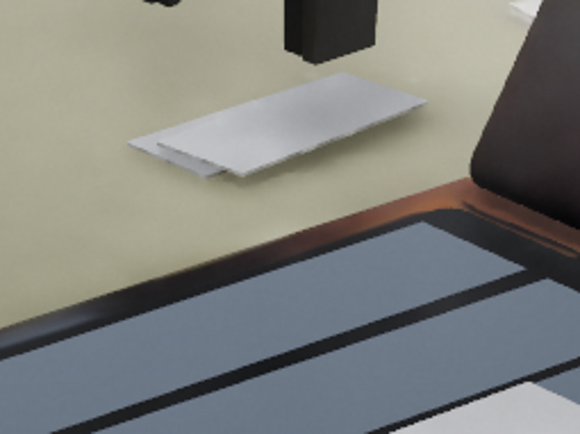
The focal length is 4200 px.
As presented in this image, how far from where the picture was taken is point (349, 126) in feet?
3.850

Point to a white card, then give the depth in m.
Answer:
(296, 128), 1.172 m

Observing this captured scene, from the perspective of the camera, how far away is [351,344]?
1020mm

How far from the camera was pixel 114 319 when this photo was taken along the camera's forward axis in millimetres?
1035

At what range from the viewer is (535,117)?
1.091m

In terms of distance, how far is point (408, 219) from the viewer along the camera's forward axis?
42.98 inches

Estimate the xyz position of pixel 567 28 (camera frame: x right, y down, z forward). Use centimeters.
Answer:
(7.2, -4.9, 109.2)

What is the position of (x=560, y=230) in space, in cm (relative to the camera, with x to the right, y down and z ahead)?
(7.0, 0.4, 108.4)

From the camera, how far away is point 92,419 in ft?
3.222

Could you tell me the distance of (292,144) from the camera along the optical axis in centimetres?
116.1

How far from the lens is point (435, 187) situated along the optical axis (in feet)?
3.648
